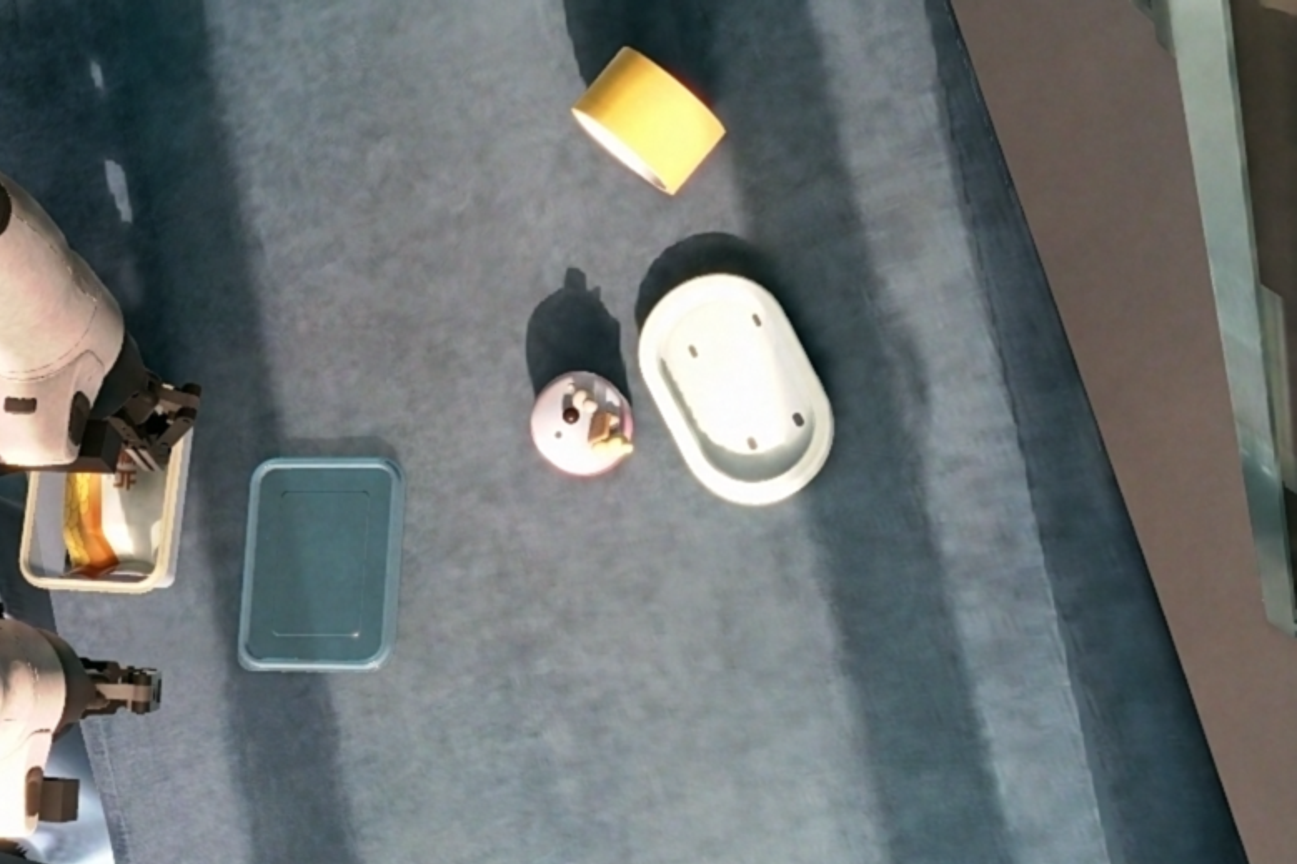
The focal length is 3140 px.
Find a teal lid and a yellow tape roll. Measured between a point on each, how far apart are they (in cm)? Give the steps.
Teal lid: at (323, 620), depth ≈ 212.6 cm
Yellow tape roll: at (625, 89), depth ≈ 206.2 cm
Gap across the image ≈ 40.5 cm
Depth gap = 212.6 − 206.2 = 6.4 cm
Straight-line distance = √(gap across the image² + depth gap²) = √(40.5² + 6.4²) = 41.0 cm
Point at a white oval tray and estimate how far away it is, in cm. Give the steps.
Location: (748, 408)
Edge pixels: (682, 283), (791, 494)
Size in the image = √((791 − 682)² + (494 − 283)²) = 237 px
True size ≈ 16.3 cm
Distance = focal length × true size ÷ size in the image = 3140 × 16.3 ÷ 237 = 216.0 cm
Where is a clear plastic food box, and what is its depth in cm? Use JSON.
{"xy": [49, 546], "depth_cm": 217.1}
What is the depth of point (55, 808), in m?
1.90
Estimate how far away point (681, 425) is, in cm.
207.2
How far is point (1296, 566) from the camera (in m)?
2.39
